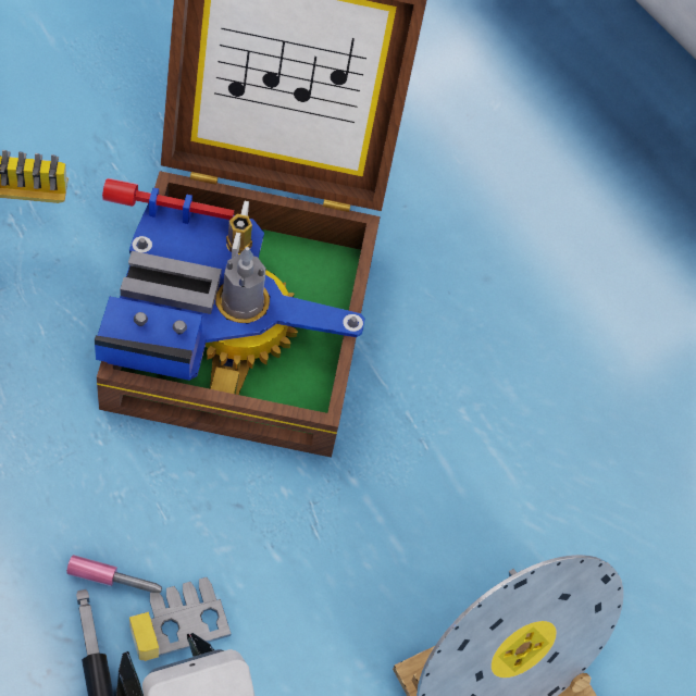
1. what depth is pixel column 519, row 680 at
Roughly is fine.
0.80 metres
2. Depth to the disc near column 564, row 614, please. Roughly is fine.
0.79 metres
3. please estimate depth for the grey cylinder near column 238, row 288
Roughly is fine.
0.88 metres
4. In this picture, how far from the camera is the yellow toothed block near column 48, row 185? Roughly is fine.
0.91 metres
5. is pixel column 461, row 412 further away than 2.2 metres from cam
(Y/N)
N
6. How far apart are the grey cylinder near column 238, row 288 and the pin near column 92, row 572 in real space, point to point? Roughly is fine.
0.19 metres
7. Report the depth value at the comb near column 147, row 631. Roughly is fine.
0.83 metres
